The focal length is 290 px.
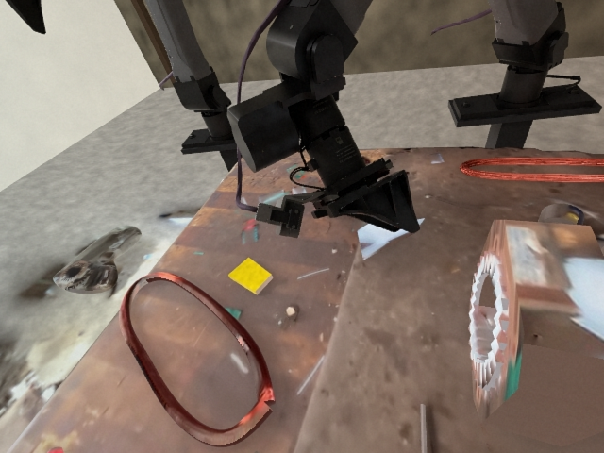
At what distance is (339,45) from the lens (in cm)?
27.0

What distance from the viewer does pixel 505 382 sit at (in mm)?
183

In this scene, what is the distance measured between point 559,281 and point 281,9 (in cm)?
33.6

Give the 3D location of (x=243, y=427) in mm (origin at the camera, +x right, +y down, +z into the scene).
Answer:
(-54, 184, 264)

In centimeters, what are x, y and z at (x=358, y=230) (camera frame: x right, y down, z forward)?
(8.1, 0.6, 41.6)

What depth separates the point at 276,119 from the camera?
1.019ft

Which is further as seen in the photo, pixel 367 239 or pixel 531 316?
pixel 367 239

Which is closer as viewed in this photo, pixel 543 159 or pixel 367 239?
pixel 367 239

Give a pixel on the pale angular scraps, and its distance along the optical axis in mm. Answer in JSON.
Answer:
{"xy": [369, 243], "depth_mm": 398}

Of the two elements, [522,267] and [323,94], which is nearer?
[522,267]

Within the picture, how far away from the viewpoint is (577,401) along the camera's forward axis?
15.4 centimetres

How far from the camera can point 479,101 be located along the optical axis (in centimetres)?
57.0

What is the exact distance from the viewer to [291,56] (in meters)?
0.27

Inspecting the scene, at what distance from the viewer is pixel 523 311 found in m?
0.17

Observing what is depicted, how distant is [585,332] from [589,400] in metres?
0.04

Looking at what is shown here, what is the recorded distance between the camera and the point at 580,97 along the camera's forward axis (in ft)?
1.67

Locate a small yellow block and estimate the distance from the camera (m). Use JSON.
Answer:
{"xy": [250, 275], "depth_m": 0.394}

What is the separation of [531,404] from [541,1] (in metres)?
0.51

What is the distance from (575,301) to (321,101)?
278mm
